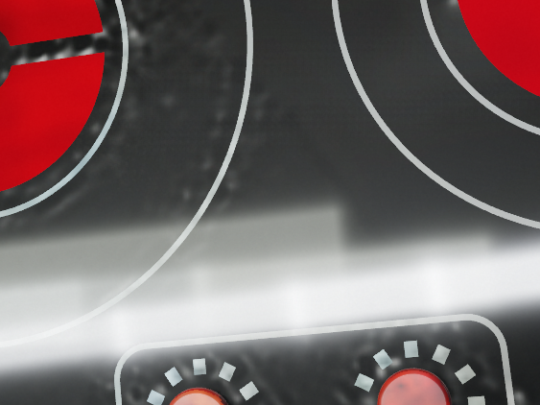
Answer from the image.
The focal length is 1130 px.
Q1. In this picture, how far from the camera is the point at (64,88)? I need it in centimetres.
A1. Roughly 20.7 centimetres

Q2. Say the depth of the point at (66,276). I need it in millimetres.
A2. Roughly 203 millimetres

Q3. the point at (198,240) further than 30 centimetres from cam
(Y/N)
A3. N

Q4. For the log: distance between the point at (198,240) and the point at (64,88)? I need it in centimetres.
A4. Roughly 3.8 centimetres

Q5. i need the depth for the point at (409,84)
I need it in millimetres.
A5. Roughly 195 millimetres

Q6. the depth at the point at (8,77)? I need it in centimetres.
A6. Roughly 21.0 centimetres

